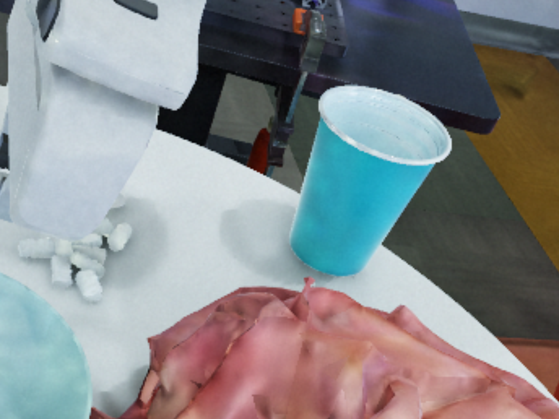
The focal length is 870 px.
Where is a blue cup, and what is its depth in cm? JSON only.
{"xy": [353, 133], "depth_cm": 64.3}
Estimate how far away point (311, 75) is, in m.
0.783
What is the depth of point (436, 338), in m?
0.492
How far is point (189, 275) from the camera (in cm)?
60.4
